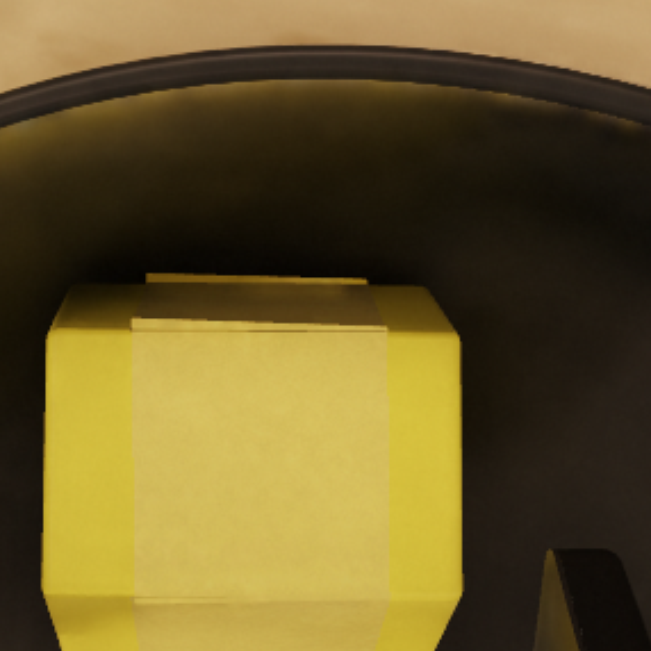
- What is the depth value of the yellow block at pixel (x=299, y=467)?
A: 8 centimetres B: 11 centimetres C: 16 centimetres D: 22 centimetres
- C
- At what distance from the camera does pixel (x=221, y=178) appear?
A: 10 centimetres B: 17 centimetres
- B
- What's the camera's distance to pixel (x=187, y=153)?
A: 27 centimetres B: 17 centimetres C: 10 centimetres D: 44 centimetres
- B
